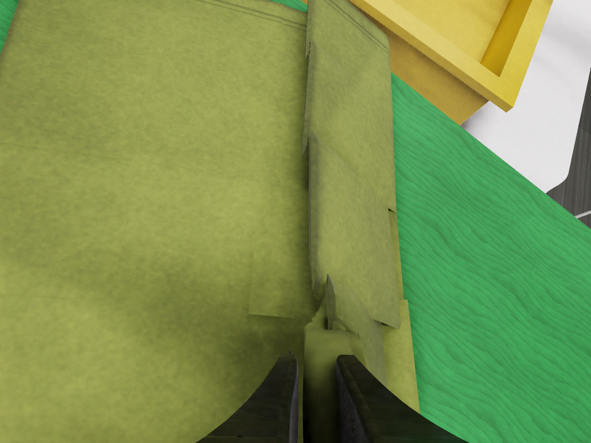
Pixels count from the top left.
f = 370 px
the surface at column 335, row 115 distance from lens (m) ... 0.208
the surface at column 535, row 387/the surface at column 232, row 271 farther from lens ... surface at column 535, row 387
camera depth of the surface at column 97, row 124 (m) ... 0.195
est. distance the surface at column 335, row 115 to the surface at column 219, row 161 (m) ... 0.070
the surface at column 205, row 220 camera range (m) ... 0.194
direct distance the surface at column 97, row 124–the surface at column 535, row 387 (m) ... 0.290
